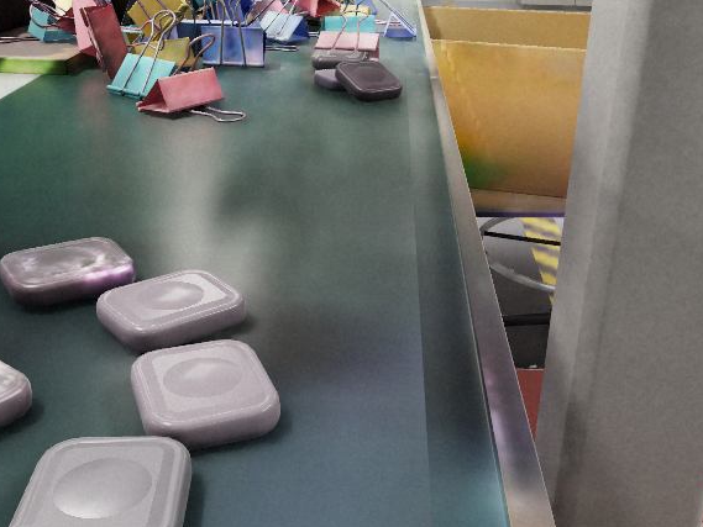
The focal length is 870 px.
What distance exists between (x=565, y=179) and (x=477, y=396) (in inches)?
47.62

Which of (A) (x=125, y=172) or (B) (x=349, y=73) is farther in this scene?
(B) (x=349, y=73)

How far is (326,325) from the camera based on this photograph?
1.056 feet

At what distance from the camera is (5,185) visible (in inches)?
18.13

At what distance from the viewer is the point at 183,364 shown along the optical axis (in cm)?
27.1

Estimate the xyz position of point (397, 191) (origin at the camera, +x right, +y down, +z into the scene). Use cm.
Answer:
(2.4, -3.8, 46.2)

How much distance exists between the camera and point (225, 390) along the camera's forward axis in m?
0.258

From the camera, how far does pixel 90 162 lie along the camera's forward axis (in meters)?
0.500

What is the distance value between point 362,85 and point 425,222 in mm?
245

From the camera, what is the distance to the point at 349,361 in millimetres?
298

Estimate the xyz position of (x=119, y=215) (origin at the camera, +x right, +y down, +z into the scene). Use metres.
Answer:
(-0.112, -0.023, 0.423)

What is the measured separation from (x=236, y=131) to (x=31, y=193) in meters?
0.154

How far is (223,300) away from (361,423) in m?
0.080

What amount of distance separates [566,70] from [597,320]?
753 mm

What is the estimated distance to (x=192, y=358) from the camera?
276 mm

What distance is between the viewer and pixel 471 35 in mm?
1752

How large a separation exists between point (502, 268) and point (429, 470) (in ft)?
4.514

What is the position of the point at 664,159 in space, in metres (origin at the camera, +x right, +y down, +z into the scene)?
(0.235, -0.077, 0.655)

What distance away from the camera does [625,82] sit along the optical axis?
2.095 feet
